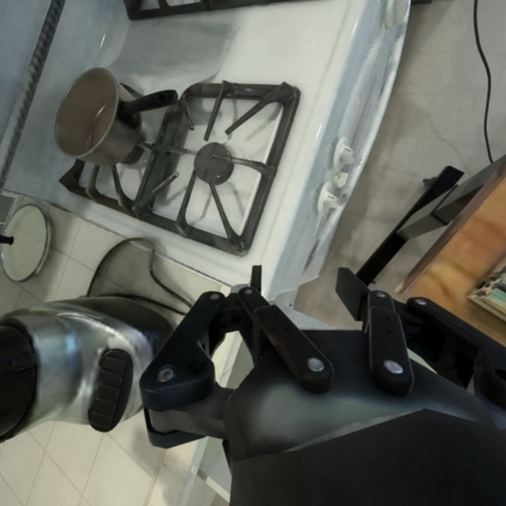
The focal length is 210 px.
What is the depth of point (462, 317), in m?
0.269
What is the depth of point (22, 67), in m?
0.371
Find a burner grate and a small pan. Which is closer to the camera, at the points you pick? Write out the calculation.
Burner grate: at (288, 99), depth ≈ 31.1 cm
Small pan: at (107, 122), depth ≈ 41.6 cm
Compare the depths: 31.1 < 41.6
Answer: burner grate
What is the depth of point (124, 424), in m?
0.337
